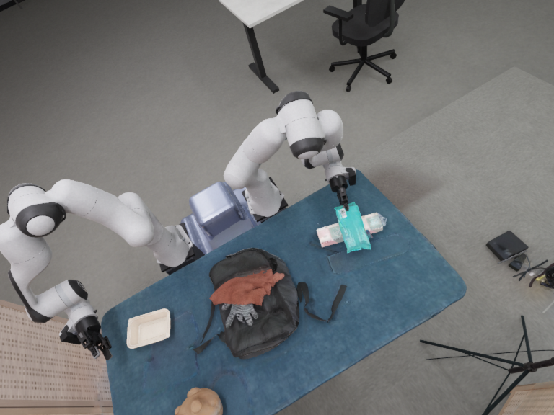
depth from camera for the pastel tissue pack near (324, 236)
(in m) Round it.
1.3 meters
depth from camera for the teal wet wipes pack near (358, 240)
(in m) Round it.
1.3 meters
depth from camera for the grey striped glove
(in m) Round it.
1.2 meters
